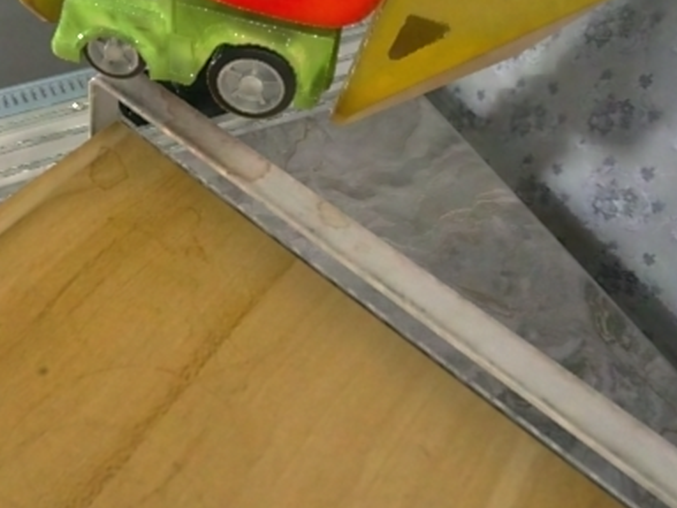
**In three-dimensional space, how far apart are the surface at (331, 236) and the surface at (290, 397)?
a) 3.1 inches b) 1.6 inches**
b

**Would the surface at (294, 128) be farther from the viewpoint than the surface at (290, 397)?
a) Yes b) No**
a

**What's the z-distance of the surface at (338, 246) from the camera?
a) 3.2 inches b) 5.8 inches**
b

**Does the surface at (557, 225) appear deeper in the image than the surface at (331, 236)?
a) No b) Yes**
b

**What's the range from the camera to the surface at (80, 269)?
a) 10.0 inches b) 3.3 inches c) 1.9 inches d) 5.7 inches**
d

